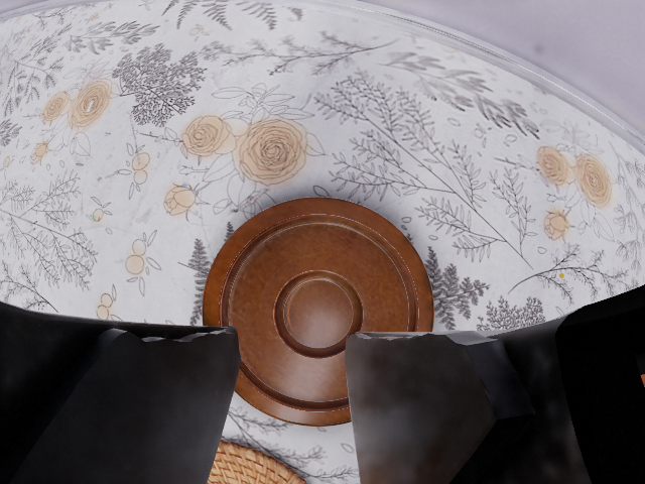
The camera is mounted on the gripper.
<question>How far does the camera sit from point (x=519, y=72)? Roughly is fine.</question>
<answer>19 cm</answer>
<question>What is the distance between the camera and point (x=534, y=89)? Roughly is fine.</question>
<answer>18 cm</answer>
<question>How far does point (x=615, y=85) lie from the point of view of this shot? Roughly is fine.</question>
<answer>17 cm</answer>
<question>Would point (x=430, y=169) be more than 13 cm from the camera in this shot? Write 1 for yes and 0 for no.</question>
<answer>1</answer>
